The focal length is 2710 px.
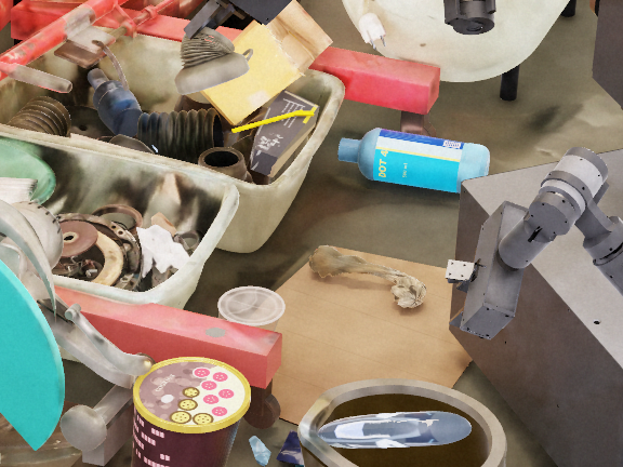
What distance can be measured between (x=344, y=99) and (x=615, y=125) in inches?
19.12

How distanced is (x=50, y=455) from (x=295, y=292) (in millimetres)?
617

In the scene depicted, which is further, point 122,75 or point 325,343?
point 122,75

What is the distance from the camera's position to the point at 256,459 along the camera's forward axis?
3.904 metres

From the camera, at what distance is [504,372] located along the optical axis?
4.022 meters

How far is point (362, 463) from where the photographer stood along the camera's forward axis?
381.1 cm

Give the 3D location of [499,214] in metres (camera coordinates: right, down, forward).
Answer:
(0.241, -0.024, 3.488)

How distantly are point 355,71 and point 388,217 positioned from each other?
26.5 centimetres

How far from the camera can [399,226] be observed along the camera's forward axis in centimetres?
452.3

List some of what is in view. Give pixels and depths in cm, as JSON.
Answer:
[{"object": "red metal bar", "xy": [84, 52], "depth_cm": 459.1}, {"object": "blue plastic bottle", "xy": [419, 152], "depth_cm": 457.3}, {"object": "jagged white scrap", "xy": [161, 255], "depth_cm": 425.6}]

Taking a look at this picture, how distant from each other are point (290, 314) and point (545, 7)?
70.8cm

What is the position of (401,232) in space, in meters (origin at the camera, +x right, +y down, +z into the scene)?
(0.150, -0.001, 4.507)

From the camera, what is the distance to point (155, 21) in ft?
15.535

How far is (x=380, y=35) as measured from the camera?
453.4 centimetres

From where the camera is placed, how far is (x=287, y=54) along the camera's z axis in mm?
4529

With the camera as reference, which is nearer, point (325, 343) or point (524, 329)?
point (524, 329)

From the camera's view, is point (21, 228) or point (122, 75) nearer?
point (21, 228)

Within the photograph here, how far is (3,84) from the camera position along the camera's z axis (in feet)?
14.895
